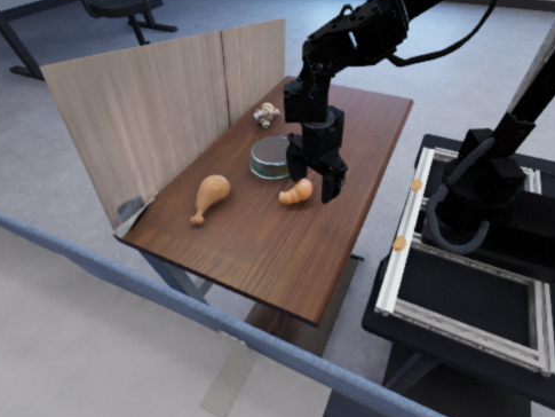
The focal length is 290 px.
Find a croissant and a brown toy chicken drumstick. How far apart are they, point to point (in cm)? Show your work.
Croissant: at (303, 185), depth ≈ 47.2 cm
Brown toy chicken drumstick: at (215, 183), depth ≈ 46.2 cm
Difference across the image ≈ 14.2 cm
Depth difference = 47.2 - 46.2 = 1.0 cm
Distance = √(difference across the image² + depth difference²) = √(14.2² + 1.0²) = 14.2 cm
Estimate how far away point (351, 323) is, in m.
1.063
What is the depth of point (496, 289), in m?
0.442
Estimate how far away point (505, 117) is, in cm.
34.3
